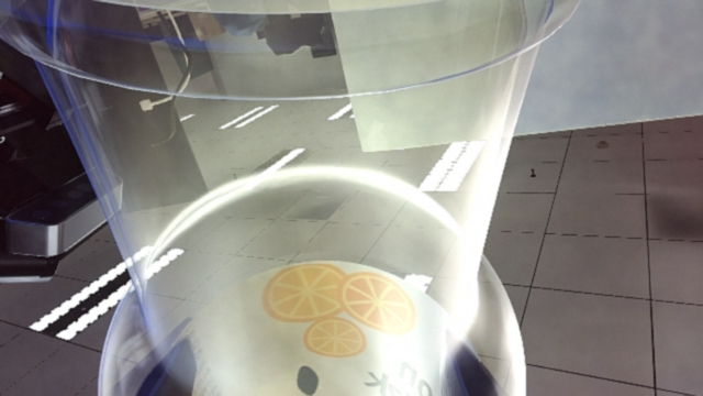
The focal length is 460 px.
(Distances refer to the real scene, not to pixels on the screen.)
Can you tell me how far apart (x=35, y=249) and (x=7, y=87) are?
124 millimetres

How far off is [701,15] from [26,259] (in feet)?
2.458

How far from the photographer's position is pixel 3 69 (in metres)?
0.294

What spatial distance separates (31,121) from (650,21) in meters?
0.673

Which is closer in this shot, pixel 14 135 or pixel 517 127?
pixel 517 127

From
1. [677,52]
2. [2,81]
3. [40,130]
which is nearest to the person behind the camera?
[2,81]

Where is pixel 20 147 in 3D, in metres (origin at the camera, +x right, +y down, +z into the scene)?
(-0.880, -0.133, 1.233)

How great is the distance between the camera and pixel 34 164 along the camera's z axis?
1276 mm

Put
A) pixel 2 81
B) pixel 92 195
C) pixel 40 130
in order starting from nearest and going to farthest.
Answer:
pixel 92 195, pixel 2 81, pixel 40 130

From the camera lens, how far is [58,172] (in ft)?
4.113

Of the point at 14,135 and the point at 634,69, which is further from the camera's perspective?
the point at 14,135

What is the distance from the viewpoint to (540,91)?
2.157 ft

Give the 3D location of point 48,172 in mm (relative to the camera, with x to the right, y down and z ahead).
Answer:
(-827, -71, 1270)

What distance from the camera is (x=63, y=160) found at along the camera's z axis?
48.12 inches

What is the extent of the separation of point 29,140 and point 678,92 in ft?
4.695

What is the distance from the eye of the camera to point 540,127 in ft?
2.228

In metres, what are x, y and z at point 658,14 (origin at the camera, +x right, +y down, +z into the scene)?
(0.383, -0.228, 0.580)

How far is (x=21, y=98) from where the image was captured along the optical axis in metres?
0.298

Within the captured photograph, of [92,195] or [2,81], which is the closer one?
[92,195]

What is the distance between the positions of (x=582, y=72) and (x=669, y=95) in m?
0.114

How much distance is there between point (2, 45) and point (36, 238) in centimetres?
13.4

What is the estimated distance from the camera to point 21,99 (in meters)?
0.298

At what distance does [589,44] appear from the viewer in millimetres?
615
